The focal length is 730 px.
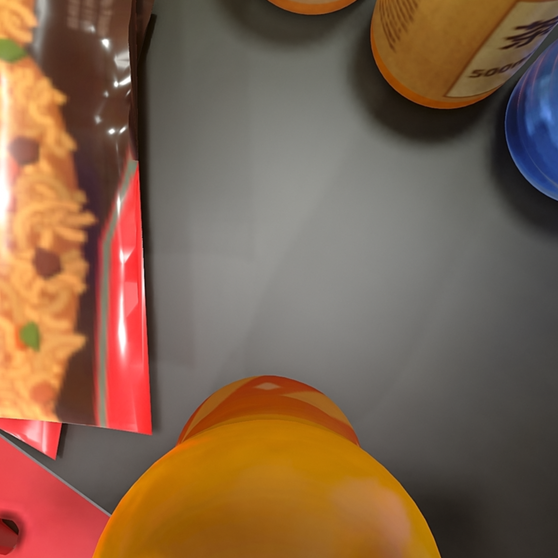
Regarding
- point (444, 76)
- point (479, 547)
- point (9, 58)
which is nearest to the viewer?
point (9, 58)

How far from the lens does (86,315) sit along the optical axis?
0.246 m

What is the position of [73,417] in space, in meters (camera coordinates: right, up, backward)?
(-0.068, -0.046, -0.245)

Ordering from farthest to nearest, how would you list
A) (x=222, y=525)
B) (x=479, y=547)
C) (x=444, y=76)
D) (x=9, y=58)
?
(x=479, y=547) → (x=444, y=76) → (x=9, y=58) → (x=222, y=525)

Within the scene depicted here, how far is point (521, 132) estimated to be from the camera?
0.930 ft

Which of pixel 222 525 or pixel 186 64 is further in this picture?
pixel 186 64

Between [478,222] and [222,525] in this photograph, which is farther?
[478,222]

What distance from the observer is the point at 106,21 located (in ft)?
0.827

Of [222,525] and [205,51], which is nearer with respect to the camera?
[222,525]

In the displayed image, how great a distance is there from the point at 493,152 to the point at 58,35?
0.180m

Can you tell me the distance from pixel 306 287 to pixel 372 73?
9.6 centimetres

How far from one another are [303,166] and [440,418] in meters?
0.119

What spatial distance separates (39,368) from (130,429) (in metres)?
0.037

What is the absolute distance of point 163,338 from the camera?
0.996 ft

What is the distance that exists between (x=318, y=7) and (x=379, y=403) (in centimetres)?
16.4

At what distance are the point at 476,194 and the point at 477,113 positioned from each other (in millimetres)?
35

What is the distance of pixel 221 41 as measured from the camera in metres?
0.311

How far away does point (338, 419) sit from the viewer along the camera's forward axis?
0.228 m

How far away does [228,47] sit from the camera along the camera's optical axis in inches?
12.26

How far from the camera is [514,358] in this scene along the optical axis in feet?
1.004

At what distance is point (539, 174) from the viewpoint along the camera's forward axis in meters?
0.290

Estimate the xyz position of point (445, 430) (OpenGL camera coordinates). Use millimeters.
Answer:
(68, -62, -304)

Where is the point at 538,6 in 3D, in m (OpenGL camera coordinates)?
(0.073, 0.077, -0.207)
